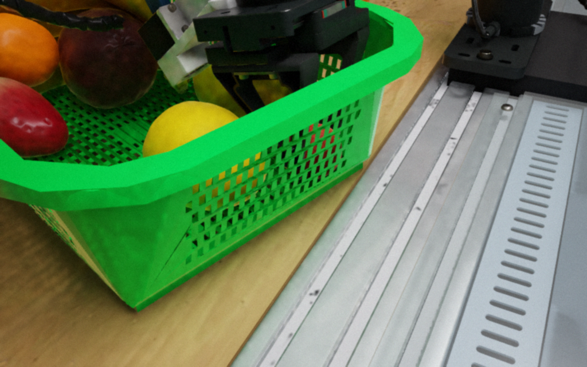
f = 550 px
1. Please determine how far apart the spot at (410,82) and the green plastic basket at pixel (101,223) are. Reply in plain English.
Roughly 344 millimetres.
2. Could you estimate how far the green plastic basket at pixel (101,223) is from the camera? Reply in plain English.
Maybe 238 millimetres.
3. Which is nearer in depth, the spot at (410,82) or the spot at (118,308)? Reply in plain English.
The spot at (118,308) sits closer.
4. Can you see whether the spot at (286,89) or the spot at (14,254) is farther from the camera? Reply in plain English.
Probably the spot at (286,89).
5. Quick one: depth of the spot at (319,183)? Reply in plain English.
That's 350 millimetres.
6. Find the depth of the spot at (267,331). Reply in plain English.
The spot at (267,331) sits about 275 millimetres away.
